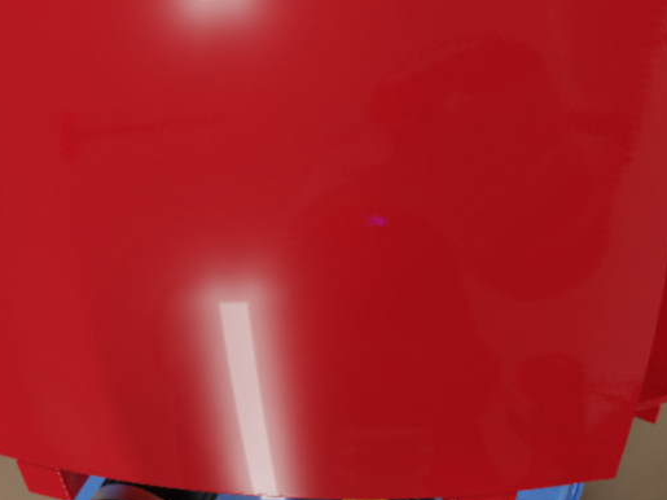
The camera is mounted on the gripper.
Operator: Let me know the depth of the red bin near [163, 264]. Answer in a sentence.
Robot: The camera depth at the red bin near [163, 264] is 0.069 m.
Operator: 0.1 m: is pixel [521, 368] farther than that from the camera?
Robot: no
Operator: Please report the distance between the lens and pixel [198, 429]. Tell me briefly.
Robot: The camera depth at pixel [198, 429] is 0.077 m.
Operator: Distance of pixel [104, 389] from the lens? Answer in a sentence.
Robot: Relative to the camera, pixel [104, 389] sits at a depth of 0.076 m.
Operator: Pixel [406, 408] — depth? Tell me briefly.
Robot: The distance from the camera to pixel [406, 408] is 0.074 m.
